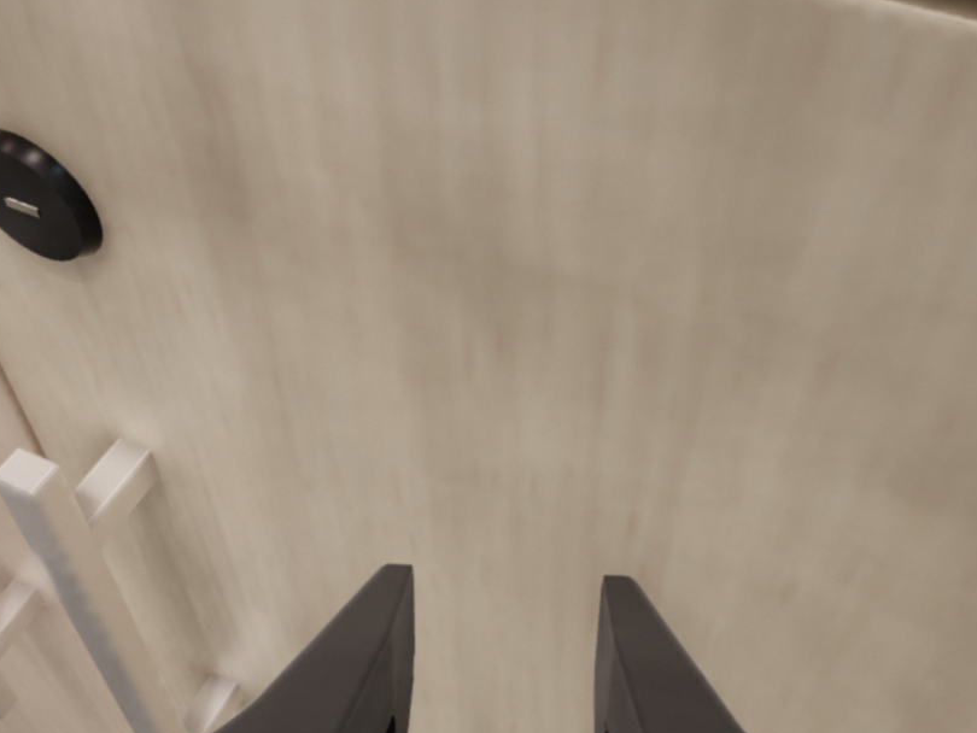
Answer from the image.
The along-axis distance from the fingertips to pixel (489,699) works out to 65mm.
For the arm to point straight at pixel (806,465), its up/down shift in the gripper's own frame is 8mm up.
The left/right gap between the gripper fingers and pixel (806,465) measures 33mm to the right.
